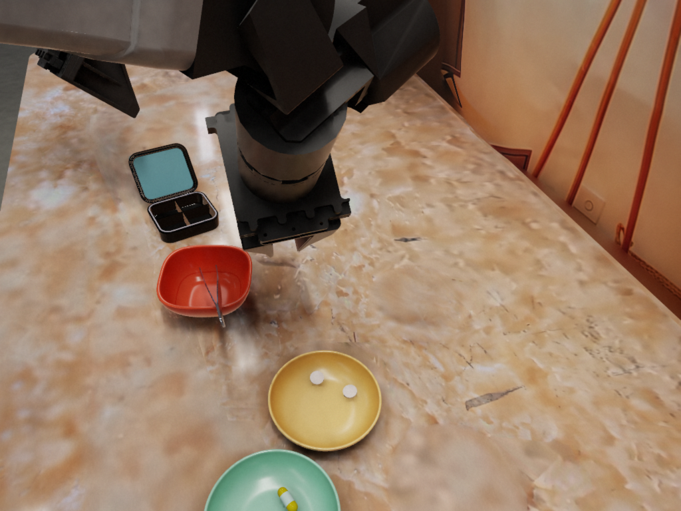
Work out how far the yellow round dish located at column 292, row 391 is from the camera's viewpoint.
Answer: 0.469 m
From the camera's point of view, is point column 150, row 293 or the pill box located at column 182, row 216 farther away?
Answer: the pill box located at column 182, row 216
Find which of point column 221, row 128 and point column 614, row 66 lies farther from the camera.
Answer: point column 614, row 66
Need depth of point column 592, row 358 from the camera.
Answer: 0.523 m
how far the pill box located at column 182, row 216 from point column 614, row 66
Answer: 0.531 m
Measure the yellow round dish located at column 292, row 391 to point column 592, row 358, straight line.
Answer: 0.302 m
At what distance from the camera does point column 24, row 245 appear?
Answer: 0.599 m
